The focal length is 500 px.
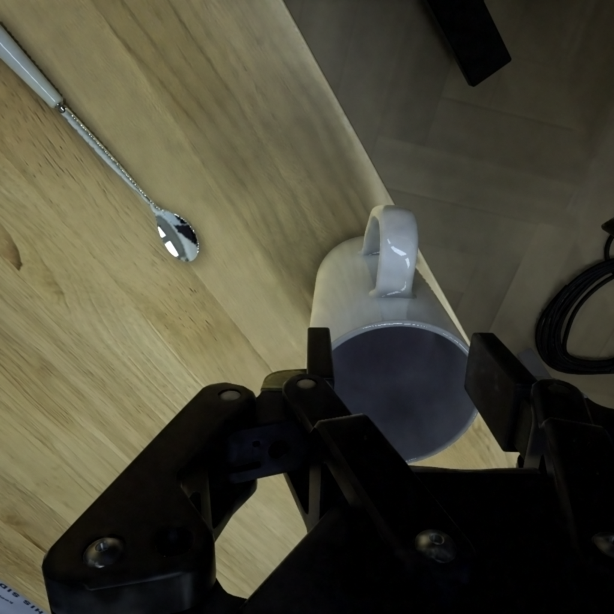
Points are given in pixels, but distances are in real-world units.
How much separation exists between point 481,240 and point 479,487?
40.35 inches

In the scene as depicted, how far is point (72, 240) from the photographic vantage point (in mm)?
333

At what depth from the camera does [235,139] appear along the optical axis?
0.30 metres

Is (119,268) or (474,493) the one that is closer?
(474,493)

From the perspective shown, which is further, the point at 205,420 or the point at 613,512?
the point at 205,420

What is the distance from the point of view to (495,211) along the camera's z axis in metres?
1.02

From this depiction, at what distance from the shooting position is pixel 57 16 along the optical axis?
272 millimetres

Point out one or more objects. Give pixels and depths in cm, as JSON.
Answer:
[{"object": "spoon", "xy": [181, 234], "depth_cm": 32.6}]

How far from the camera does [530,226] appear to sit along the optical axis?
1030 mm

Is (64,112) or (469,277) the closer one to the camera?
(64,112)

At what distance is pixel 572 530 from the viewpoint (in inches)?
2.94

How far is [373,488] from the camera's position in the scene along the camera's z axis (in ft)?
0.27

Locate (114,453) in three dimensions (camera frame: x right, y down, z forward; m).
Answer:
(-0.162, 0.123, 0.423)

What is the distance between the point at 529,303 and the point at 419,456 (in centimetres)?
97.2

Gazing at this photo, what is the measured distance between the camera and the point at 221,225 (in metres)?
0.33

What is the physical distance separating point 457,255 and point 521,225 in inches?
5.50

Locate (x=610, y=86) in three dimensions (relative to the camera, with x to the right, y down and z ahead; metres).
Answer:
(0.546, -0.397, 0.903)

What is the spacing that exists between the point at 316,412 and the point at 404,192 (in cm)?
94.6
